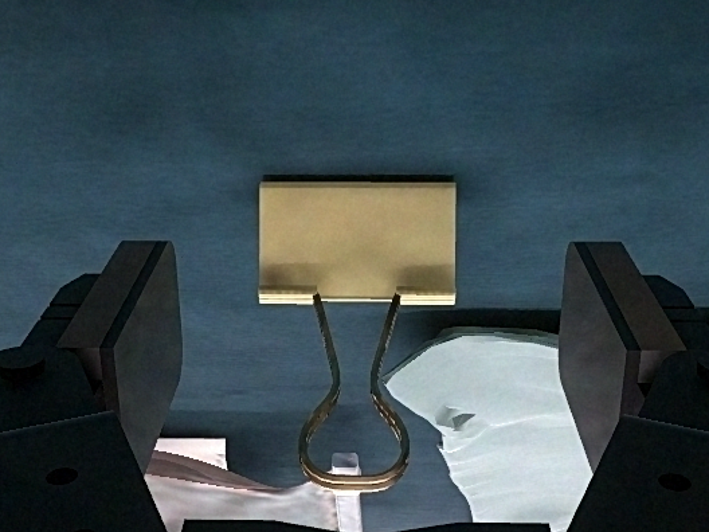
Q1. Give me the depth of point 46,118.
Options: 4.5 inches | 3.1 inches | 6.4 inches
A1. 6.4 inches

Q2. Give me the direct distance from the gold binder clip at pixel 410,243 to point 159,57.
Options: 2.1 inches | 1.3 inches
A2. 2.1 inches

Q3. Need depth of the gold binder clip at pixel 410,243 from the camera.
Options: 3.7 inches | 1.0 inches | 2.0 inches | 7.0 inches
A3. 7.0 inches

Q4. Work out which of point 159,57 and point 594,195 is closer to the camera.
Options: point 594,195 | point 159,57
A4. point 159,57

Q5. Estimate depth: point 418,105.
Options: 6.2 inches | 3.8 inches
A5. 6.2 inches

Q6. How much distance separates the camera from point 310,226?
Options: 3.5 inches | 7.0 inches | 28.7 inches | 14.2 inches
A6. 7.0 inches

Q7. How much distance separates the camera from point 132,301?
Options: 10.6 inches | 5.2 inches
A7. 5.2 inches

